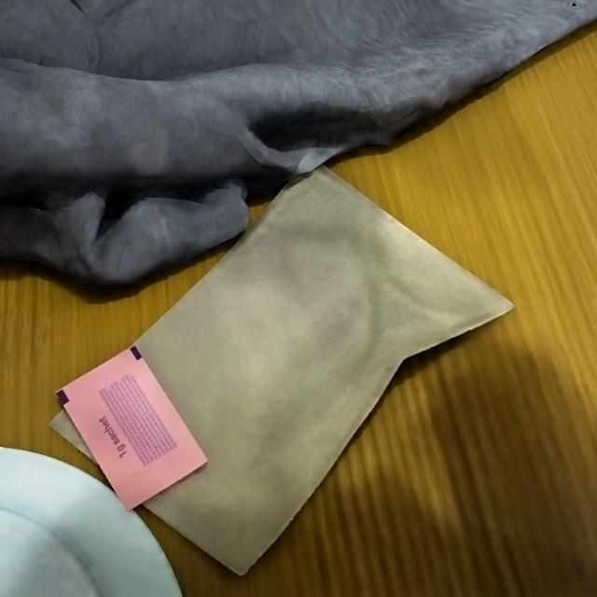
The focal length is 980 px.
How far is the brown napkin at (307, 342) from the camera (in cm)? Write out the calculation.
Physical size: about 15.4 cm
Endpoints: (149, 509), (413, 232)
Apparent size = sqrt((413 - 149)^2 + (509 - 232)^2) = 383 px
Depth = focal length * physical size / apparent size = 980 * 15.4 / 383 = 39.4 cm
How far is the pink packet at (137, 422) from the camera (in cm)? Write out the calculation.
Physical size: about 3.5 cm
Endpoints: (91, 451), (171, 403)
Apparent size = sqrt((171 - 91)^2 + (451 - 403)^2) = 93 px
Depth = focal length * physical size / apparent size = 980 * 3.5 / 93 = 36.9 cm
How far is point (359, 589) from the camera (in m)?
0.329
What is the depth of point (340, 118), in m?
0.420
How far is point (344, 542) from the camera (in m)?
0.339
